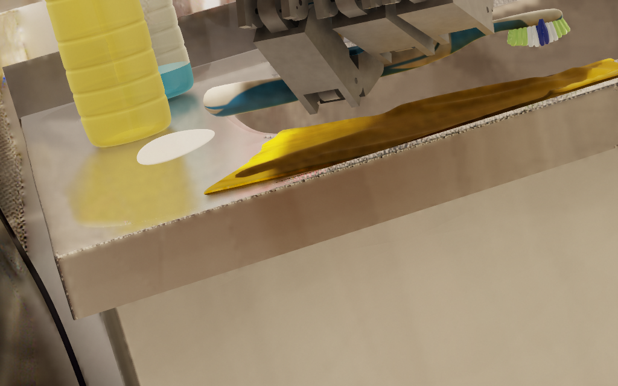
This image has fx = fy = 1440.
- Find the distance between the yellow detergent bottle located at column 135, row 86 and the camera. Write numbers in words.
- ninety-two centimetres
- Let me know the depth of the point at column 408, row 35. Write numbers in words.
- sixty-five centimetres
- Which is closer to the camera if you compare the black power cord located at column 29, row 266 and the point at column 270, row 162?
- the point at column 270, row 162
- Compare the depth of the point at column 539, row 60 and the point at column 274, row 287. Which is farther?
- the point at column 539, row 60
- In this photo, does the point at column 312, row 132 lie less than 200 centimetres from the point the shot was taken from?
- yes
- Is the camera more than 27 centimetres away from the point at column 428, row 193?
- yes
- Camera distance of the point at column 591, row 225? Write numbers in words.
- seventy-three centimetres
